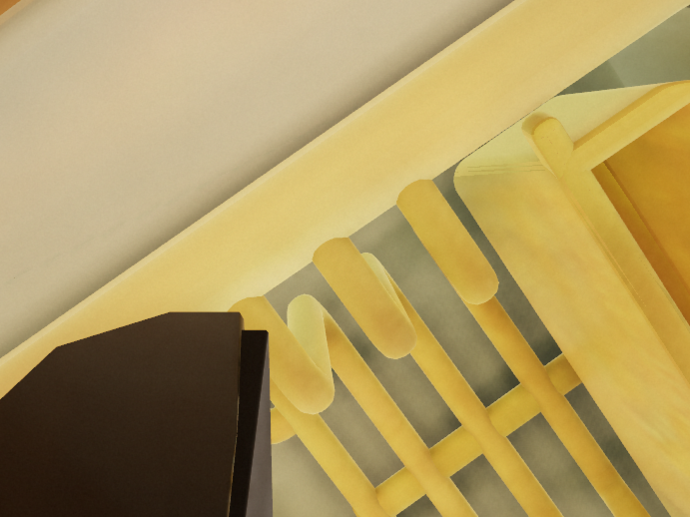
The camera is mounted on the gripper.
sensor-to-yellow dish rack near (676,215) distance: 120 mm
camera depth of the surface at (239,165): 94 mm
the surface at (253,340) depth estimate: 69 mm
